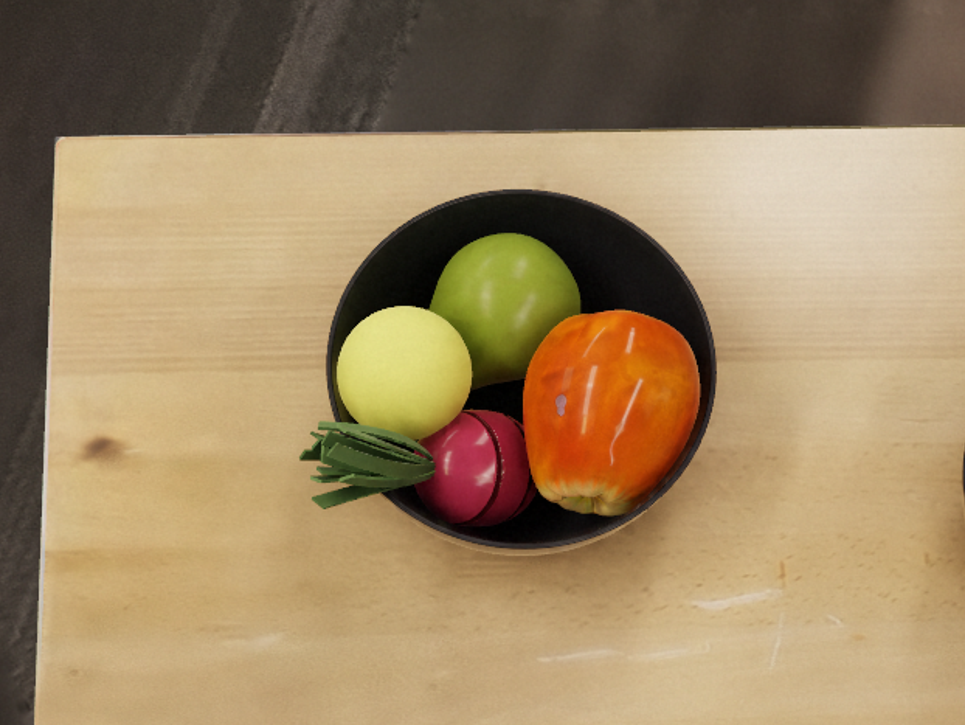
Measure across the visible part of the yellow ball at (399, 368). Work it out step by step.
Physical size: about 5.8 cm
Edges: (341, 352), (469, 389)
Size in pixels = sqrt((469 - 341)^2 + (389 - 352)^2) = 133 px
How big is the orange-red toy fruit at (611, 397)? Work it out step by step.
Physical size: about 9.0 cm
Edges: (611, 310), (611, 515)
Size in pixels = 515 - 310 = 205 px
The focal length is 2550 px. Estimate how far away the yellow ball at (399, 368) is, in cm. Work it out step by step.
Distance from the camera = focal length * physical size / size in pixels = 2550 * 5.8 / 133 = 111.2 cm
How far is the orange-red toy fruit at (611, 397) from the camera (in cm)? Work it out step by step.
Distance from the camera = focal length * physical size / size in pixels = 2550 * 9.0 / 205 = 112.0 cm
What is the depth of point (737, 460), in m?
1.17
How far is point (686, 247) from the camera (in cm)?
121.1
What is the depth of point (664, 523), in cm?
115.8
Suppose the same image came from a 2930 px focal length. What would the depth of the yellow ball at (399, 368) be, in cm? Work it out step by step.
Distance from the camera = focal length * physical size / size in pixels = 2930 * 5.8 / 133 = 127.8 cm
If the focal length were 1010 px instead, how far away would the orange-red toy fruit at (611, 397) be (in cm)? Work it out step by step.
Distance from the camera = focal length * physical size / size in pixels = 1010 * 9.0 / 205 = 44.3 cm
